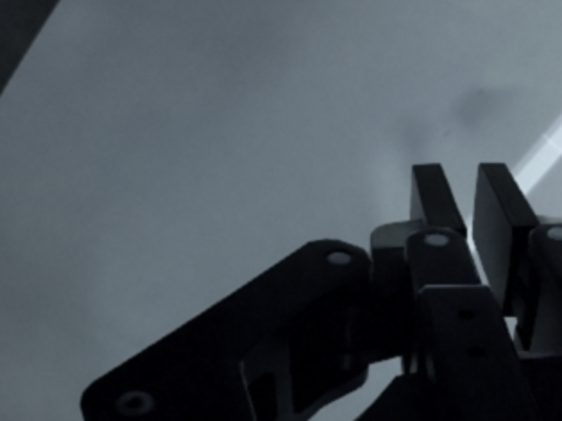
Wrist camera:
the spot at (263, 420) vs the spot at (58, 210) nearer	the spot at (263, 420)
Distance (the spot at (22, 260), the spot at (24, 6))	93 centimetres
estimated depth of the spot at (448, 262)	11 centimetres
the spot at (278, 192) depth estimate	25 centimetres
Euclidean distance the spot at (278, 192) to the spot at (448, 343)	17 centimetres
